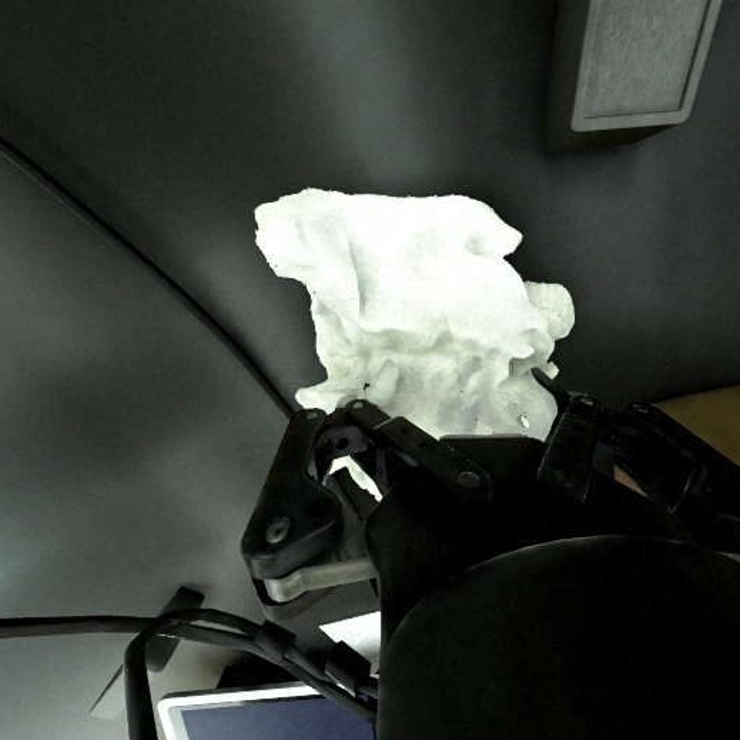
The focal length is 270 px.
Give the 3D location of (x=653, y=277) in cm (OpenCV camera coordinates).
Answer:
(18.2, -6.0, 13.9)

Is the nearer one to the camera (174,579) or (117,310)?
(117,310)

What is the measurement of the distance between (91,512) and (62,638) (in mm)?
249

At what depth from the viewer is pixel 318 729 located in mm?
344

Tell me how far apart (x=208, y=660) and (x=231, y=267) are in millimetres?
508

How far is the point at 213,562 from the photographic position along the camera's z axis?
0.309 meters

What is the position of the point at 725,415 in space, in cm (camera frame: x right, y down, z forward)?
(23.6, 2.8, 14.4)

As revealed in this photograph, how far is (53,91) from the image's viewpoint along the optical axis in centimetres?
14.7

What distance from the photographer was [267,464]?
9.54 inches

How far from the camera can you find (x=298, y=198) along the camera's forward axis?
11.6 cm

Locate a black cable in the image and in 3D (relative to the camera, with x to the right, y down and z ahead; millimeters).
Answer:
(275,397), at (-62, 16, 204)

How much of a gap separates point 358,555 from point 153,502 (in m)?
0.285

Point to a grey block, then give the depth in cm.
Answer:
[640,56], 8.3 cm

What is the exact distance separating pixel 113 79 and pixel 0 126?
6.7 centimetres

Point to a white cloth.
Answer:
(432, 277)

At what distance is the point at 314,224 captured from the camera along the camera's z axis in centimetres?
11.2

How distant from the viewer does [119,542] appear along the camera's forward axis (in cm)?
30.7

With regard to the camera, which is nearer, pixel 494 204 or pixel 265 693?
pixel 494 204

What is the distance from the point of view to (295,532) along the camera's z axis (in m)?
0.069

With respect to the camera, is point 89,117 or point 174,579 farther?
point 174,579
